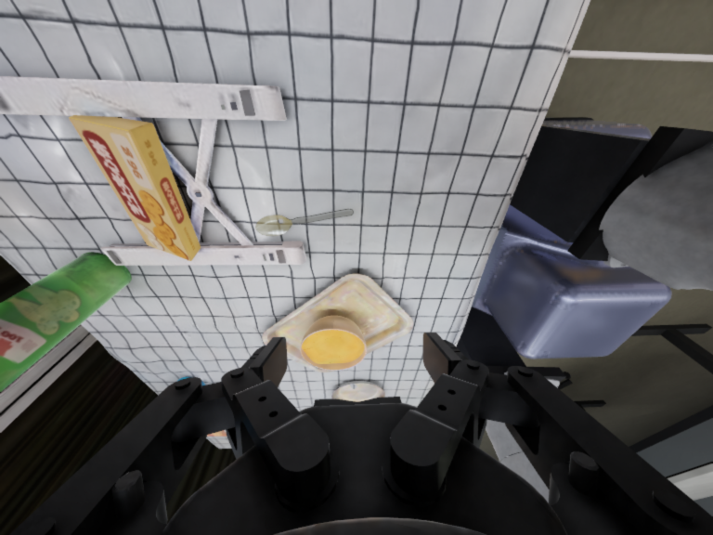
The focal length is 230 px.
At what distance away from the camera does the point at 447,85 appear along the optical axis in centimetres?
23.4

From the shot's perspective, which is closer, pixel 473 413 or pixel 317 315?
pixel 473 413

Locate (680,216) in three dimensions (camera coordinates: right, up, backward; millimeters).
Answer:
(349, 55, -247)

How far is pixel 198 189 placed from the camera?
278 millimetres

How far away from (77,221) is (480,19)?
52.4 cm

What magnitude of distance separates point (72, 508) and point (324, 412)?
0.185 ft

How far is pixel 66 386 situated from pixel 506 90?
1.081 metres

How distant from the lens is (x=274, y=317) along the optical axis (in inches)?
17.05

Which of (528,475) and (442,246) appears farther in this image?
(528,475)

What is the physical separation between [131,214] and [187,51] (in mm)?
194

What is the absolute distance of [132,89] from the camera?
0.713ft

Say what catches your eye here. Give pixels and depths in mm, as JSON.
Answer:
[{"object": "translucent spoon", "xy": [272, 224], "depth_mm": 315}, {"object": "yellow snack box", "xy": [132, 169], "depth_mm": 237}, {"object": "white folding stand", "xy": [95, 95], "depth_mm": 220}]

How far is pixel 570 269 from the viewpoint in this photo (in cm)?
43.1

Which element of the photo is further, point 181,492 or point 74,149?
point 181,492

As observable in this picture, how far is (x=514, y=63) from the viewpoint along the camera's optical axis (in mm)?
224

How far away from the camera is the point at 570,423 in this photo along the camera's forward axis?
0.223 feet

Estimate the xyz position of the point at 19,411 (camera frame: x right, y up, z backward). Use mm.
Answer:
(-725, -311, -494)

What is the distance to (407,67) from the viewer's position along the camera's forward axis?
0.227m
